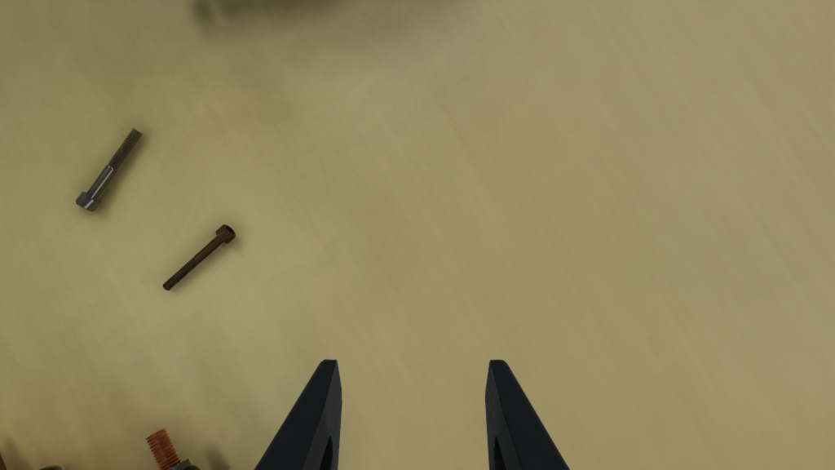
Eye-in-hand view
fingertip-to-thin dark brown bolt seen at (x=228, y=236) distance: 5 inches
the bolt seen at (x=89, y=198) left or right of hand: left
the spot at (x=101, y=176) forward offset from fingertips along the gripper's axis: 5 inches
